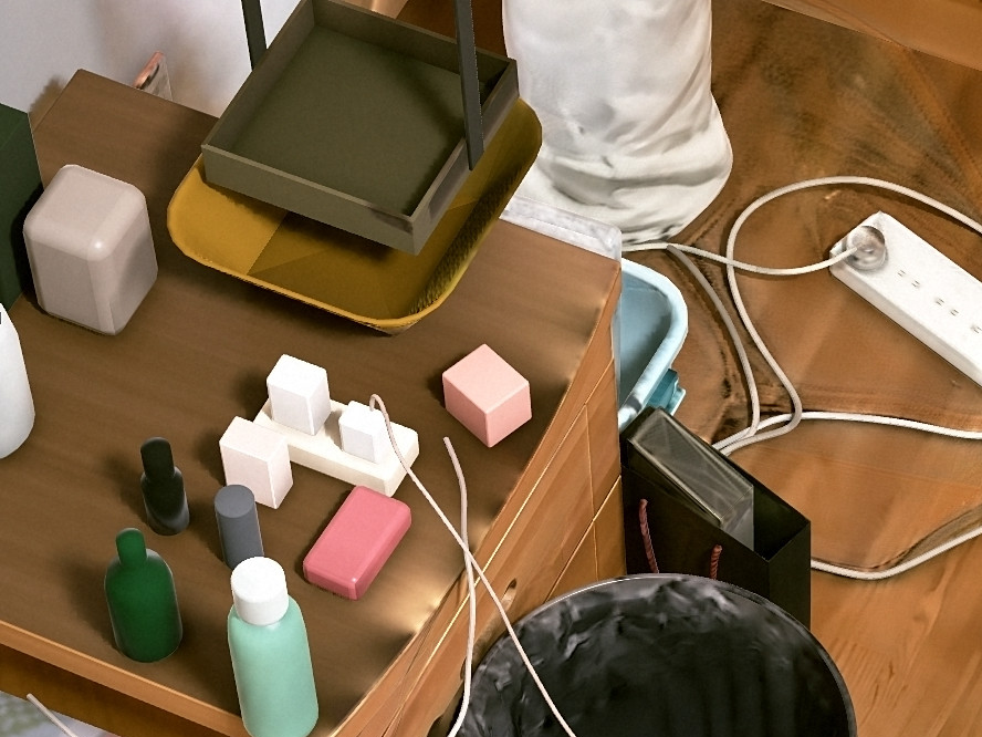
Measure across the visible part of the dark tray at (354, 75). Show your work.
True size ~ 18.3 cm
Opposite edges: (250, 61), (488, 143)
Apparent size = sqrt((488 - 250)**2 + (143 - 61)**2) = 252 px
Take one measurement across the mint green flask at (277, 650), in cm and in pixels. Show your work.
True size ~ 5.1 cm
Opposite edges: (231, 659), (308, 645)
Apparent size = sqrt((308 - 231)**2 + (659 - 645)**2) = 78 px
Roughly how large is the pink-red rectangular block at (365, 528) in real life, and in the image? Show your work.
True size ~ 7.8 cm
Opposite edges: (325, 588), (388, 496)
Apparent size = sqrt((388 - 325)**2 + (588 - 496)**2) = 112 px
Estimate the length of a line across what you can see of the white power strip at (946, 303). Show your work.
True size ~ 7.2 cm
Opposite edges: (919, 341), (969, 274)
Apparent size = sqrt((969 - 919)**2 + (341 - 274)**2) = 84 px
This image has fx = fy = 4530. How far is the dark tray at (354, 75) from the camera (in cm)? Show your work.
Depth = focal length * true size / apparent size = 4530 * 18.3 / 252 = 329.0 cm
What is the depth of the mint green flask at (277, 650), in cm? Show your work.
Depth = focal length * true size / apparent size = 4530 * 5.1 / 78 = 296.2 cm
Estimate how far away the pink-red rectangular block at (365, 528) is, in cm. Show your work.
Depth = focal length * true size / apparent size = 4530 * 7.8 / 112 = 315.5 cm
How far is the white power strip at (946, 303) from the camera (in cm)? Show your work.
Depth = focal length * true size / apparent size = 4530 * 7.2 / 84 = 388.3 cm
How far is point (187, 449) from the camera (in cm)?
315.8
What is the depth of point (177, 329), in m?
3.22
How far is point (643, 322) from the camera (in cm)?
364.9
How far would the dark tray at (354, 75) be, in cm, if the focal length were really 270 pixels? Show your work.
Depth = focal length * true size / apparent size = 270 * 18.3 / 252 = 19.6 cm
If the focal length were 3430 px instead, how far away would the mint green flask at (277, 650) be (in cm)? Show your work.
Depth = focal length * true size / apparent size = 3430 * 5.1 / 78 = 224.3 cm
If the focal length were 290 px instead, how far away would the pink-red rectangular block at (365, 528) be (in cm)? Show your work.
Depth = focal length * true size / apparent size = 290 * 7.8 / 112 = 20.2 cm
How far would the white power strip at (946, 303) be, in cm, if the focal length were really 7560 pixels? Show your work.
Depth = focal length * true size / apparent size = 7560 * 7.2 / 84 = 648.0 cm
